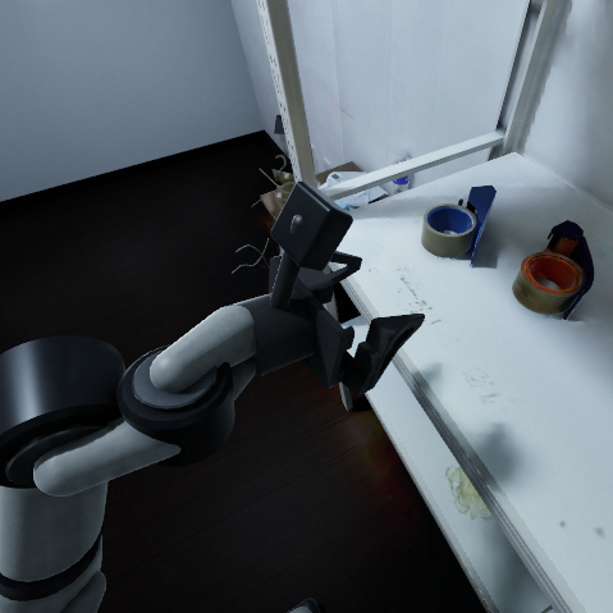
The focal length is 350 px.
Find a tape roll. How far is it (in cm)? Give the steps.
Location: (434, 243)
Endpoints: (422, 224), (473, 237)
Size in pixels = √((473 − 422)² + (237 − 224)²) = 53 px
Actual size ≈ 8.5 cm
Depth = focal length × actual size / size in pixels = 350 × 8.5 / 53 = 56.1 cm
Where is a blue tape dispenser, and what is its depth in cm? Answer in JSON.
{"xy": [481, 201], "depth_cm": 58.6}
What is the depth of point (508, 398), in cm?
43.7
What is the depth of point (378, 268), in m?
0.587
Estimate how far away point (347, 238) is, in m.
0.636
